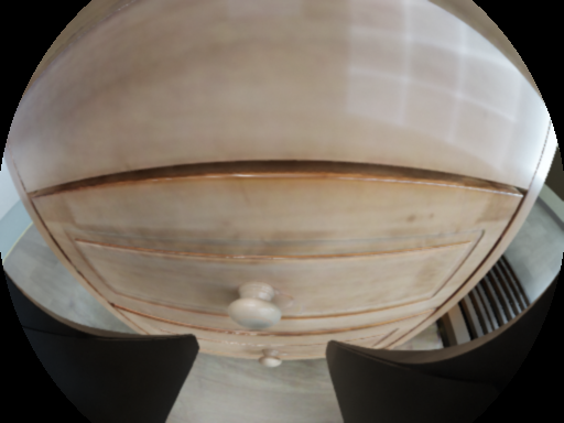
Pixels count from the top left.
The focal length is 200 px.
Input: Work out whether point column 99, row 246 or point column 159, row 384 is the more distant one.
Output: Point column 99, row 246.
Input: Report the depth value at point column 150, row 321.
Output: 16.5 cm.
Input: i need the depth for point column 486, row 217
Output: 7.4 cm.
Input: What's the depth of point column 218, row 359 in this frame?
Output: 32.4 cm.
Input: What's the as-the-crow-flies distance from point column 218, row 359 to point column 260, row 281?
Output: 38.3 cm.
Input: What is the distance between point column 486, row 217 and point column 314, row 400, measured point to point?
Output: 41.5 cm.
